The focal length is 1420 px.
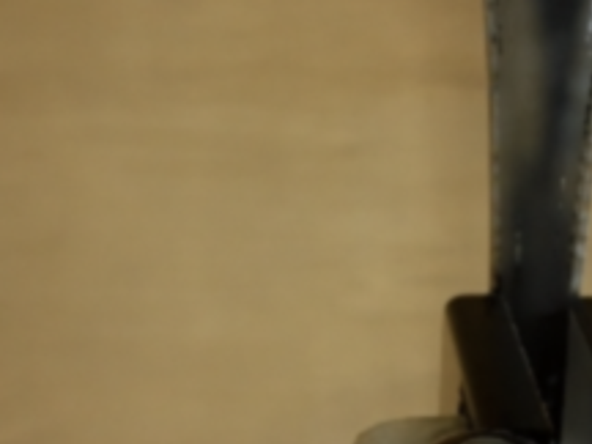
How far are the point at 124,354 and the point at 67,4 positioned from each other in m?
0.058

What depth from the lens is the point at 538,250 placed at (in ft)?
0.536

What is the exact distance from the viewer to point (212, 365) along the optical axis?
0.233m

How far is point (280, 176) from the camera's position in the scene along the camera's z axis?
22.2 cm

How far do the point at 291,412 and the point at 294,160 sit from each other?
4.4 cm

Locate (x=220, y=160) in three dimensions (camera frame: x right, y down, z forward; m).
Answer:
(-0.012, -0.010, 0.221)

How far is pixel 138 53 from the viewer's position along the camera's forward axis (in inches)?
8.47

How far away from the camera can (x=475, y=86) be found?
21.7cm

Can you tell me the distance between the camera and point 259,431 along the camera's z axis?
0.237 meters

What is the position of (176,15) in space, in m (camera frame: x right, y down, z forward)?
(-0.018, -0.031, 0.213)

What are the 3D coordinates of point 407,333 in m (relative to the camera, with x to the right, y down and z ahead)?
(0.018, 0.018, 0.231)

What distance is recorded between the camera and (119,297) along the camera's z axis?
0.229 metres

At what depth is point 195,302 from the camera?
22.9cm

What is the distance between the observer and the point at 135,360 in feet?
0.763
